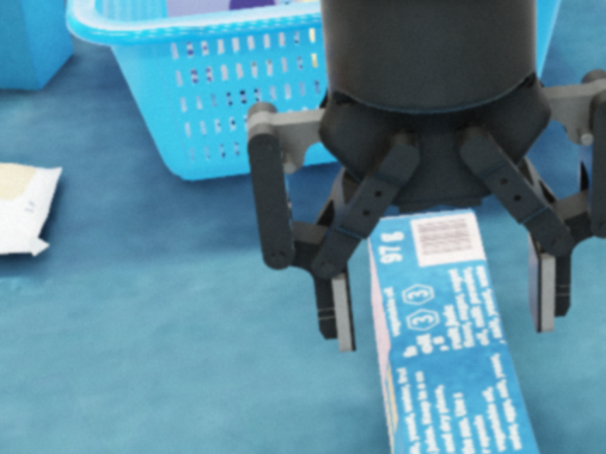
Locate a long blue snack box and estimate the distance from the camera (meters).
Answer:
[436, 279], 0.604 meters

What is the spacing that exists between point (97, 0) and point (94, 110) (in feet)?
0.457

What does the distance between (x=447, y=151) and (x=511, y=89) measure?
0.041 metres

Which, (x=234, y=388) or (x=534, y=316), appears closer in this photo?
(x=534, y=316)

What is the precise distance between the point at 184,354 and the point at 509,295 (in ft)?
0.494

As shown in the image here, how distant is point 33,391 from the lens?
639 millimetres

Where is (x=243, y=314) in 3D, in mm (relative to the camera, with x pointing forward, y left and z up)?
(673, 27, -40)

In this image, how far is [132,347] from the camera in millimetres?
659

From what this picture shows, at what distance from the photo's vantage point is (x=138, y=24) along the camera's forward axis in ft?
2.294

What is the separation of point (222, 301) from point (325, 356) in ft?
0.223

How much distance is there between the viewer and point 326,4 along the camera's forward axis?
1.610 ft

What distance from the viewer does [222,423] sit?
60.8 cm

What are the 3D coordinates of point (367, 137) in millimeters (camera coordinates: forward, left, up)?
(521, -23, 32)

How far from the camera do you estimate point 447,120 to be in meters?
0.518

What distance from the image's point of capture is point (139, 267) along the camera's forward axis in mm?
714

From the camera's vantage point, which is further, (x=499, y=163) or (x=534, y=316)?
(x=534, y=316)

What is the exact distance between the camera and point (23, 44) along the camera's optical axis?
2.873ft

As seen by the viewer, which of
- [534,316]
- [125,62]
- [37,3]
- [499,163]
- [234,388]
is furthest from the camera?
[37,3]
